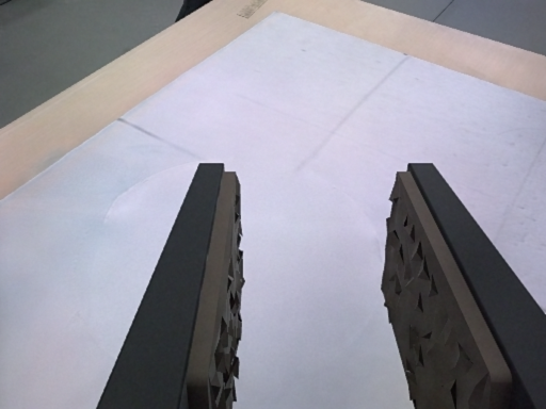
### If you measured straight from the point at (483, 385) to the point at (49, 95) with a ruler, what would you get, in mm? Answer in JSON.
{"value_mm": 1633}

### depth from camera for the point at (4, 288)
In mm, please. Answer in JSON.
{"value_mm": 290}

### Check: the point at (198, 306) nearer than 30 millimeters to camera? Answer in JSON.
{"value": false}

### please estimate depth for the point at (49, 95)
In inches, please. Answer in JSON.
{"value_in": 59.9}

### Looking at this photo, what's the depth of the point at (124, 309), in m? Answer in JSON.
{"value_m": 0.282}

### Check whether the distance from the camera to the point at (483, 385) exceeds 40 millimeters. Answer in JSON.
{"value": true}

